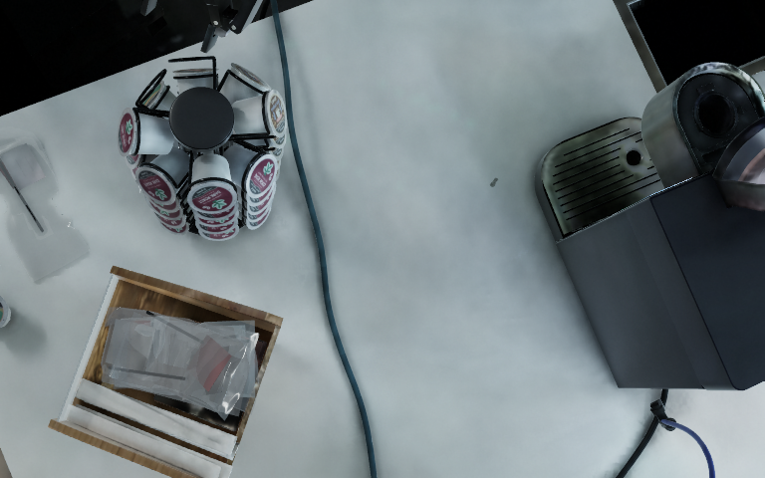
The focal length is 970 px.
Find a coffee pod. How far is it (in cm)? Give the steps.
Location: (161, 184)
Endpoints: (135, 177), (177, 193)
Size in the image = √((177 − 135)² + (193 − 177)²) = 45 px
True size ≈ 4.9 cm
Depth = focal length × true size ÷ size in the image = 970 × 4.9 ÷ 45 = 105.6 cm
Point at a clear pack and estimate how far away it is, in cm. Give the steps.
Location: (169, 367)
Endpoints: (160, 395), (176, 316)
Size in the image = √((176 − 160)² + (395 − 316)²) = 81 px
True size ≈ 7.6 cm
Depth = focal length × true size ÷ size in the image = 970 × 7.6 ÷ 81 = 91.0 cm
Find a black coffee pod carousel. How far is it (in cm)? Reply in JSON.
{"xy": [194, 121], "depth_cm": 97.3}
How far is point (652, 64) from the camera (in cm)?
142.5
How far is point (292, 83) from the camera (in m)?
1.345
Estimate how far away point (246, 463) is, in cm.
126.3
